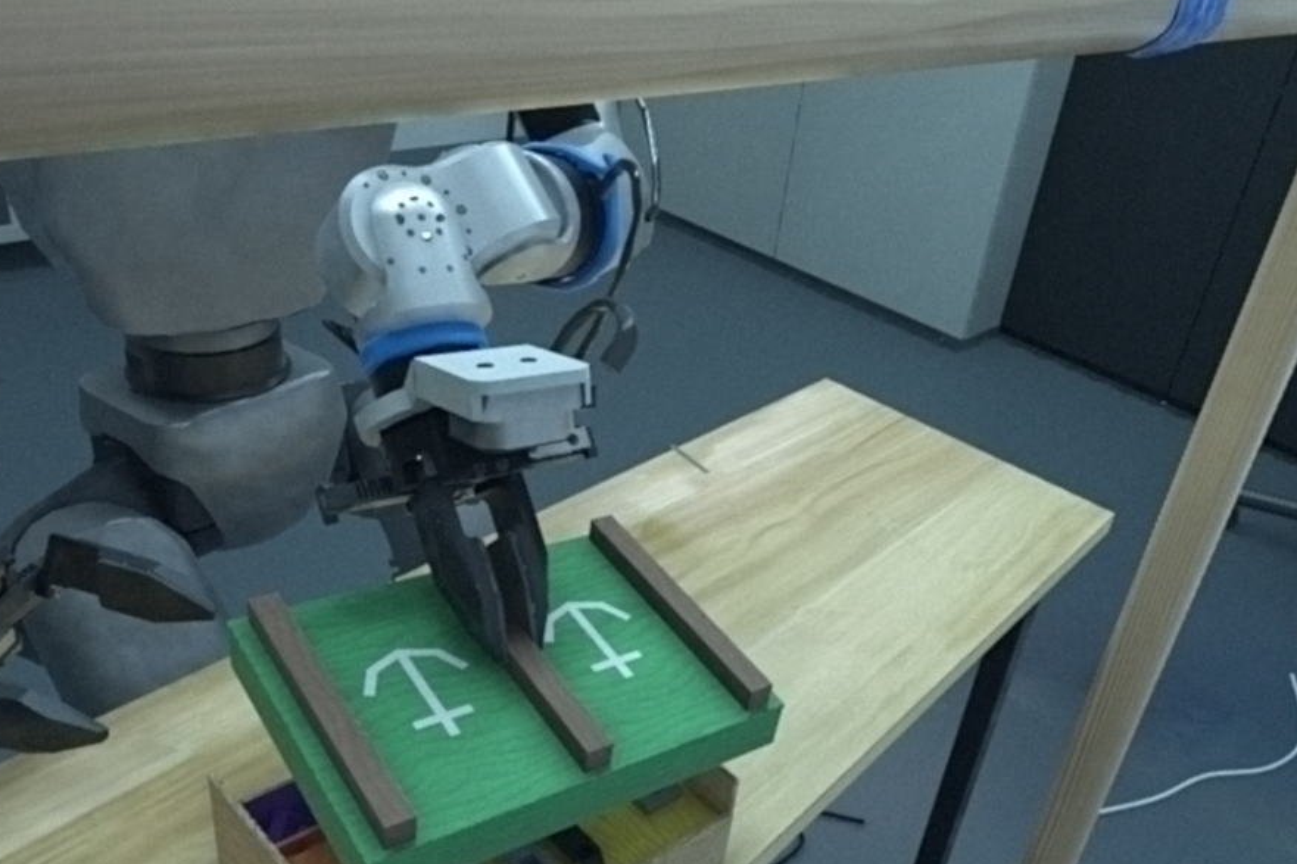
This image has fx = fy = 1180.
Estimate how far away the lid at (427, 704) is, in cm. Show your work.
Real size ≈ 18.2 cm
Endpoints: (285, 763), (690, 597)
Size in the image = √((690 - 285)² + (763 - 597)²) = 438 px
Distance = focal length × real size / size in the image = 1180 × 18.2 / 438 = 49.0 cm
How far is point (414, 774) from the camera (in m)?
0.445
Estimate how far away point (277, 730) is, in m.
0.463
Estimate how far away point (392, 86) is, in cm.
14.3
